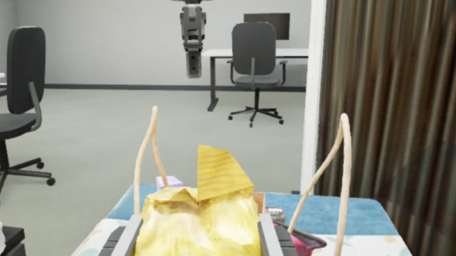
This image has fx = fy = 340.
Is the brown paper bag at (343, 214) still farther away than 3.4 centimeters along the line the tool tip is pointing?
No.
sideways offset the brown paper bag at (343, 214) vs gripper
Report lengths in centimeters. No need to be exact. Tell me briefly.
Around 7 centimeters right.
